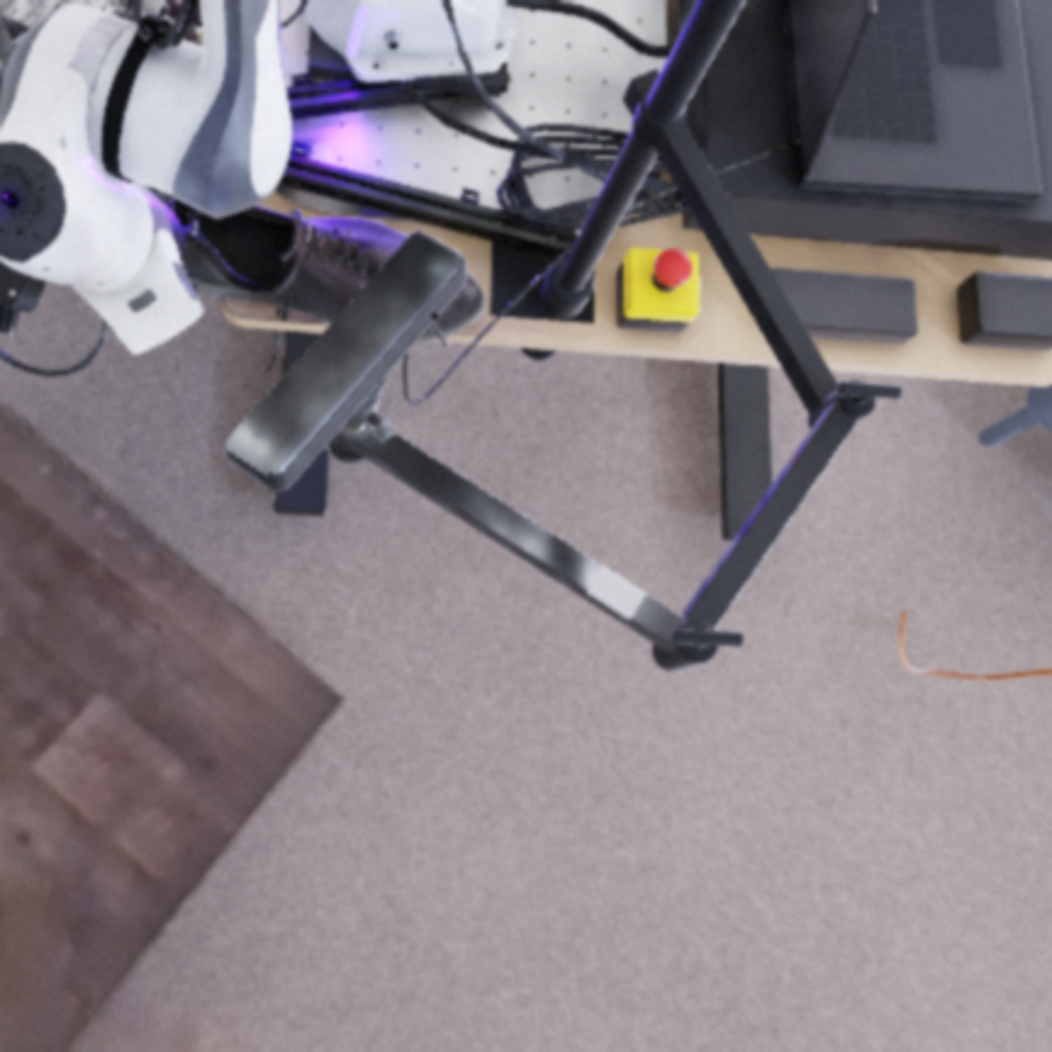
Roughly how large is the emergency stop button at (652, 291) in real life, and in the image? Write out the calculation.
Real span ≈ 8.3 cm
Opposite edges: (616, 291), (698, 291)
Apparent span = 698 − 616 = 82 px
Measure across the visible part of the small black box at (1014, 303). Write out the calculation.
Real span ≈ 7.6 cm
Opposite edges: (1011, 347), (1016, 275)
Apparent span = √((1016 − 1011)² + (347 − 275)²) = 72 px
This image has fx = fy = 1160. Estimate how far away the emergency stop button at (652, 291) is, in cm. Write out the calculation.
Distance = focal length × real span ÷ apparent span = 1160 × 8.3 ÷ 82 = 117.4 cm
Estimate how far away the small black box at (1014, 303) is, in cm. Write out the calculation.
Distance = focal length × real span ÷ apparent span = 1160 × 7.6 ÷ 72 = 122.4 cm
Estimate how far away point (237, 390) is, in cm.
194.1
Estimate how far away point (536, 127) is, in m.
1.203
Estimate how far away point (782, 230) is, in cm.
123.5
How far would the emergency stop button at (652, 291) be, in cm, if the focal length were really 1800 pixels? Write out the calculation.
Distance = focal length × real span ÷ apparent span = 1800 × 8.3 ÷ 82 = 182.2 cm
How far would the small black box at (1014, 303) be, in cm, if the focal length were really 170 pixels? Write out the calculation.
Distance = focal length × real span ÷ apparent span = 170 × 7.6 ÷ 72 = 17.9 cm
